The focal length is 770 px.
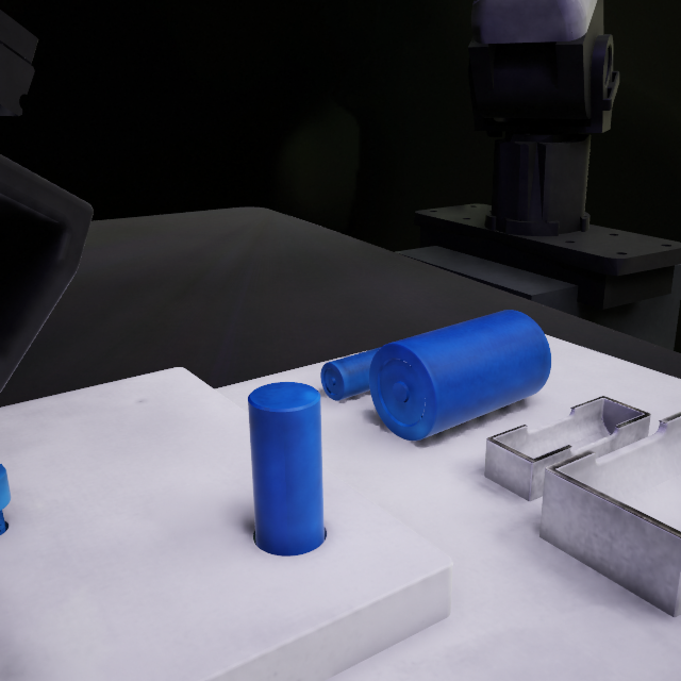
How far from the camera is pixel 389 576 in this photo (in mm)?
165

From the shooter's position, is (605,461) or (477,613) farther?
(605,461)

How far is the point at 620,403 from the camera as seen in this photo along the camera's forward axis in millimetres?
251

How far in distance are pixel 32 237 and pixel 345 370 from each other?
0.195 m

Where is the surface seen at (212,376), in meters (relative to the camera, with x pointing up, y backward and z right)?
(-0.015, -0.332, -0.055)

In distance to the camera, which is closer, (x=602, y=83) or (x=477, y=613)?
(x=477, y=613)

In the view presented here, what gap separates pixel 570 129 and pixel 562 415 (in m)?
0.275

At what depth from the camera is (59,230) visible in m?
0.091

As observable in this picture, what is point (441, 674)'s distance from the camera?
0.156 meters

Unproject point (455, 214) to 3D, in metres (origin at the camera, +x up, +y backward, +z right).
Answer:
(0.095, -0.584, 0.087)

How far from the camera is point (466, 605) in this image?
0.176m

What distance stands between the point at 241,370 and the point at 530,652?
0.201 meters

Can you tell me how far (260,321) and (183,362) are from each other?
0.065m

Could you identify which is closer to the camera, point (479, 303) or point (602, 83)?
point (479, 303)

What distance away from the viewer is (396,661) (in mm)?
160

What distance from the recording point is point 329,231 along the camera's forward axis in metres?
0.630

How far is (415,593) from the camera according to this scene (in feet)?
0.538
